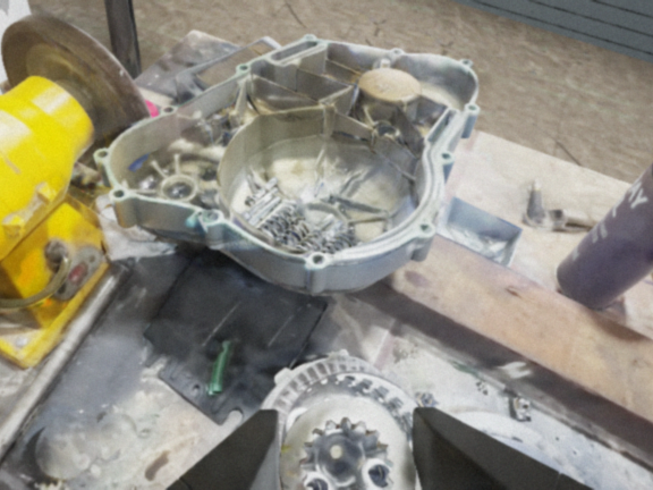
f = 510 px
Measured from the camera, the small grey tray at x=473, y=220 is 44.1 cm away.
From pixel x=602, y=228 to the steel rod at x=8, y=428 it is 42.4 cm.
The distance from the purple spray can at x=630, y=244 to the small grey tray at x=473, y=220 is 11.7 cm.
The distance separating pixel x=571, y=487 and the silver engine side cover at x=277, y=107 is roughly 36.8 cm.
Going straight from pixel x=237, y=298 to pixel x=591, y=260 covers 26.5 cm.
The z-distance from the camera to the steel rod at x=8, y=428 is 31.1 cm.
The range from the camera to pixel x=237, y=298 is 38.4 cm.
